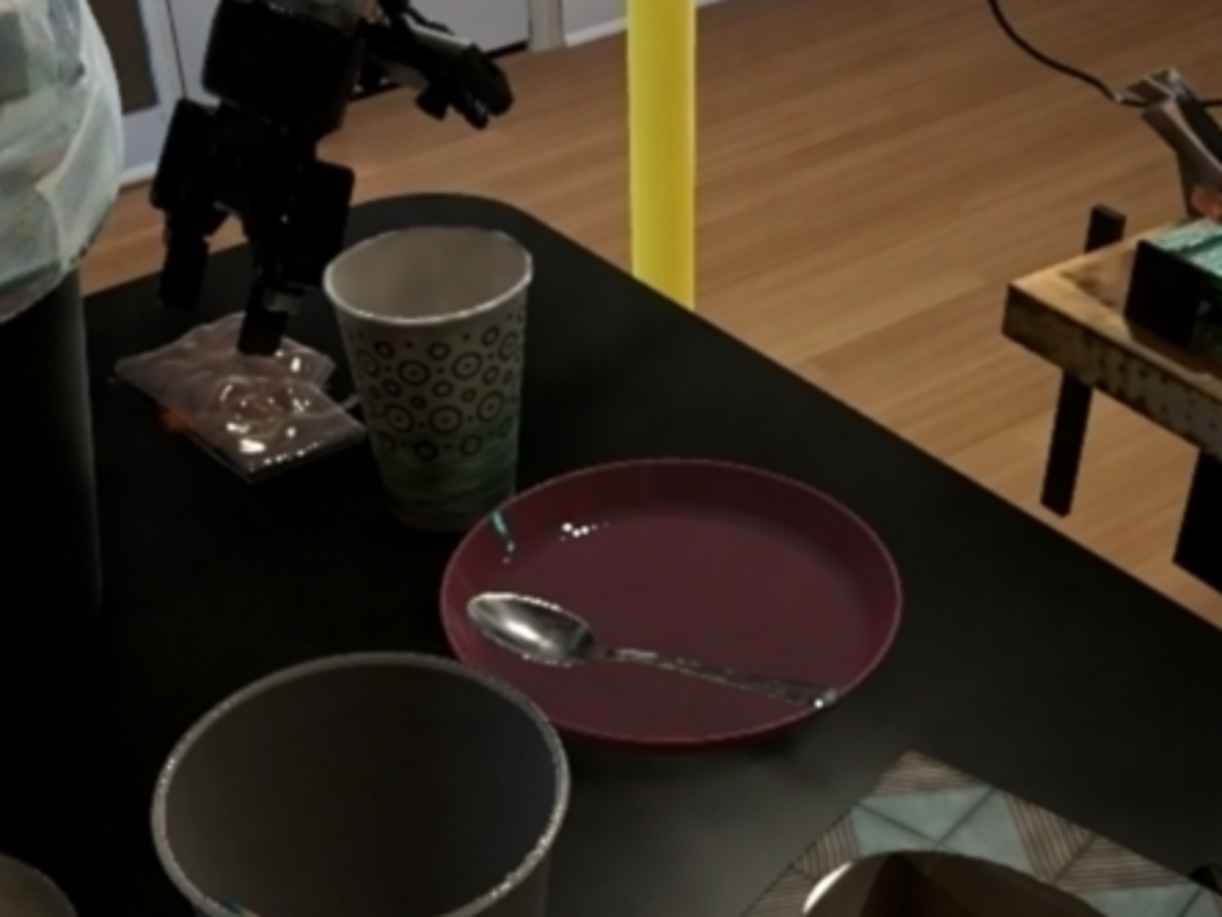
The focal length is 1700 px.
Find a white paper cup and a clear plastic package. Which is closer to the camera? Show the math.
White paper cup: at (425, 370), depth ≈ 70.6 cm
Clear plastic package: at (221, 397), depth ≈ 83.2 cm
Comparison: 70.6 < 83.2
Closer: white paper cup
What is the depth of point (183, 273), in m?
0.918
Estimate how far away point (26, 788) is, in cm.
66.0
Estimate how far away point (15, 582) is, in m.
0.657
